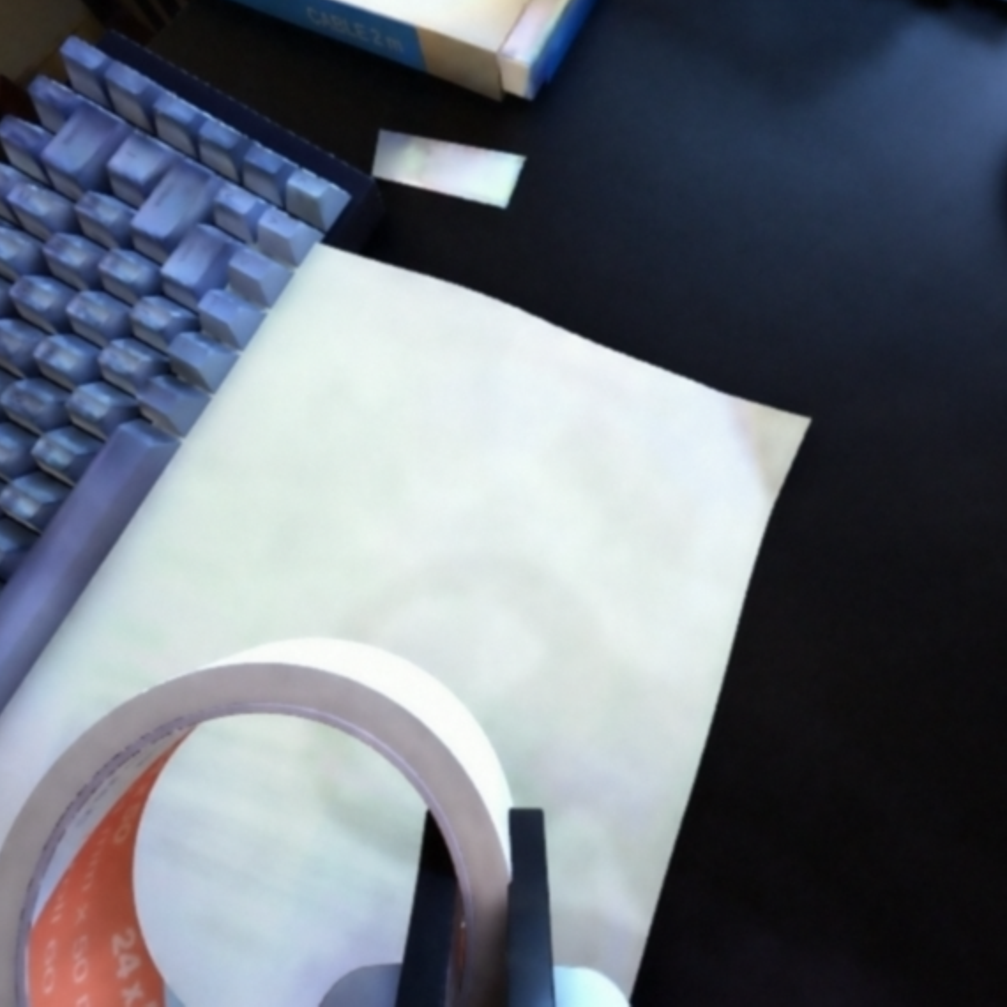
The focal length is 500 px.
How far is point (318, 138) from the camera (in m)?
0.23
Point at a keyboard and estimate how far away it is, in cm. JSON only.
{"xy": [143, 174], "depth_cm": 18.0}
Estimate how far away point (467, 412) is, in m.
0.18
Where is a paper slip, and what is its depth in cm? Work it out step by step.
Location: (477, 172)
Edge pixels: (376, 154), (515, 182)
Size in pixels = sqrt((515 - 376)^2 + (182 - 154)^2) = 142 px
Physical size ≈ 6.4 cm
Distance = focal length * physical size / size in pixels = 500 * 6.4 / 142 = 22.5 cm
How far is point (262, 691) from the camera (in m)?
0.09
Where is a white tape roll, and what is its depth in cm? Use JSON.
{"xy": [64, 944], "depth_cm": 9.2}
